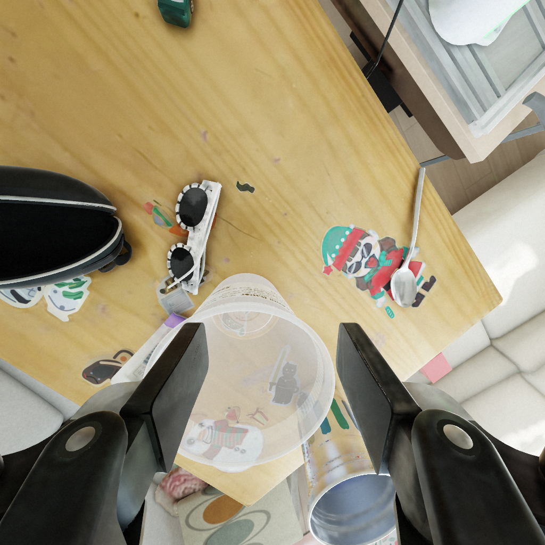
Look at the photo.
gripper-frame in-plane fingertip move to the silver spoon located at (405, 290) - 17.1 cm to the right, then 5.1 cm down.
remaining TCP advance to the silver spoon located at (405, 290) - 18.1 cm.
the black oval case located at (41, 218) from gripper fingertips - 27.4 cm.
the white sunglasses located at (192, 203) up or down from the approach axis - Up.
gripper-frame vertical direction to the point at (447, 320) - Down.
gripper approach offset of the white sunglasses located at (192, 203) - 15.2 cm.
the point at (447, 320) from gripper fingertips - 32.9 cm.
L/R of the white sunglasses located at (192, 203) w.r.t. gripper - Left.
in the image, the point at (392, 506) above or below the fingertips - Below.
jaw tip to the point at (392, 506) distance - 26.5 cm.
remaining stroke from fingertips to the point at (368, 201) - 18.8 cm.
